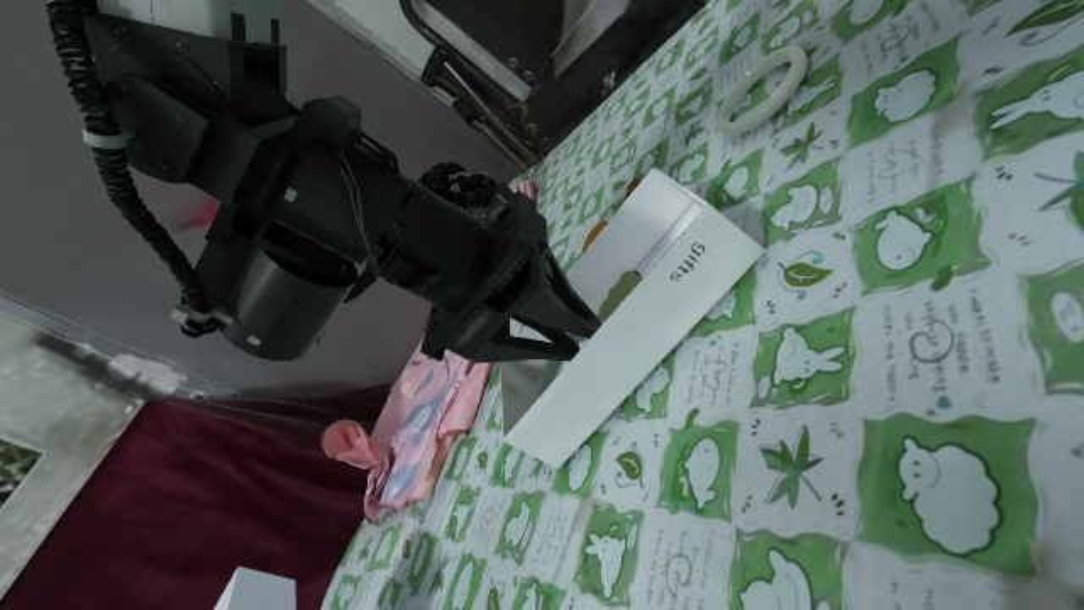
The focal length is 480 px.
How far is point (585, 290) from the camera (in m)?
0.37
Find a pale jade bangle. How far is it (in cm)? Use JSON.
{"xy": [783, 56], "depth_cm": 33.8}
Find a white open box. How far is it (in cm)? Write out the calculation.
Pixel: (669, 290)
Edges: (514, 447), (711, 206)
Size in pixels = √((711 - 514)² + (447 - 206)²) = 311 px
Physical size ≈ 18.7 cm
Distance from the camera = focal length · physical size / size in pixels = 480 · 18.7 / 311 = 28.9 cm
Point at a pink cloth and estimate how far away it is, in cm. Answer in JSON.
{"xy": [395, 444], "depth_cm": 62.8}
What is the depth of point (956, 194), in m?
0.19
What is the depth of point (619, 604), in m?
0.22
